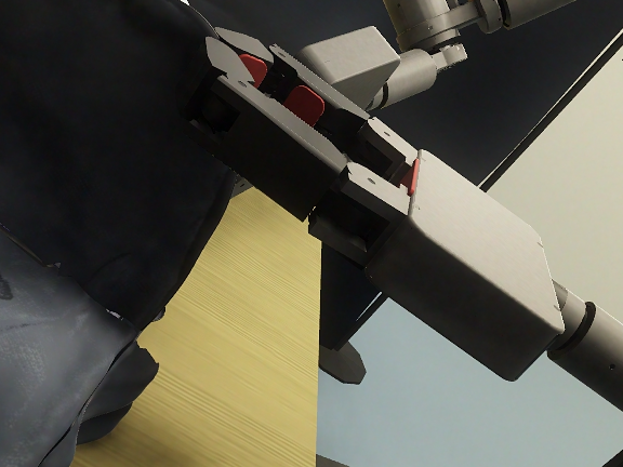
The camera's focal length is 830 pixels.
When you look at this photo, can you tell me which of the two, the spot at (168,43) or the spot at (379,71), is positioned farther away from the camera that took it? Use a full sentence.

Of the spot at (168,43) and the spot at (379,71), the camera is farther from the spot at (379,71).

Given the spot at (243,459) and the spot at (314,278), return the one closer to the camera. Use a full sentence.

Between the spot at (243,459) and the spot at (314,278), the one closer to the camera is the spot at (243,459).

what is distance of the spot at (549,0) to the camera
Use a full sentence.

The distance between the camera and the spot at (549,0) comes out to 0.944 m.

Estimate the camera's range to the spot at (115,310). Use a full sentence.

From the lens, the spot at (115,310) is about 0.609 m away.

distance from camera to the spot at (20,360)? Use a full sentence.

The spot at (20,360) lies at roughly 0.538 m from the camera.

